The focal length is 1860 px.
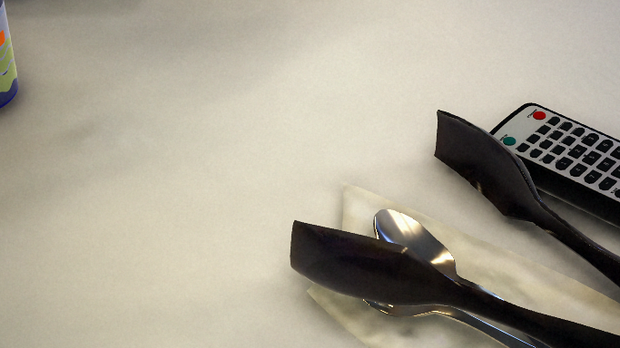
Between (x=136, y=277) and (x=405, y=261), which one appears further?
(x=136, y=277)

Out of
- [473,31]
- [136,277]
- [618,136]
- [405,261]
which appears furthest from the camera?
[473,31]

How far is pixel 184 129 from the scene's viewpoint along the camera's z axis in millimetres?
1135

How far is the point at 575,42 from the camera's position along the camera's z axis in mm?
1186

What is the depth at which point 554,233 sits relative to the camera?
1.024m

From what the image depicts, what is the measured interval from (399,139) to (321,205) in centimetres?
7.5

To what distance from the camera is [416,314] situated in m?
0.992

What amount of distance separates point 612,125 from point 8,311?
0.377m

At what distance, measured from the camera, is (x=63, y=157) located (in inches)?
44.05

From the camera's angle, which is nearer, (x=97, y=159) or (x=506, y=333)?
(x=506, y=333)

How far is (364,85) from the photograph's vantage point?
116.0 centimetres

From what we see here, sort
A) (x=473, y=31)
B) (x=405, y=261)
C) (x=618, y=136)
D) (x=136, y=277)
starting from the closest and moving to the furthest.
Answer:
(x=405, y=261) < (x=136, y=277) < (x=618, y=136) < (x=473, y=31)

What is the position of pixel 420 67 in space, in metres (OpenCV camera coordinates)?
(0.070, -0.067, 1.172)

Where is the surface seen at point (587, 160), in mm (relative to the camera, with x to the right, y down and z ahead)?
(159, -8, 1060)

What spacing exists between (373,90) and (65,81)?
0.642 feet

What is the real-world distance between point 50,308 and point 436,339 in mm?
213

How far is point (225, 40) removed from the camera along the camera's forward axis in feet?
3.947

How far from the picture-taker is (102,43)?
1.206m

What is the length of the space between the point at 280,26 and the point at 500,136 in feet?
0.649

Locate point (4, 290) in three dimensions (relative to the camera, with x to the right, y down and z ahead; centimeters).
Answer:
(-17.0, 6.5, 103.2)

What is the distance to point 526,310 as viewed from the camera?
959 millimetres

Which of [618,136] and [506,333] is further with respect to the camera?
[618,136]

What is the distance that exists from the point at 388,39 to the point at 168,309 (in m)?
0.274
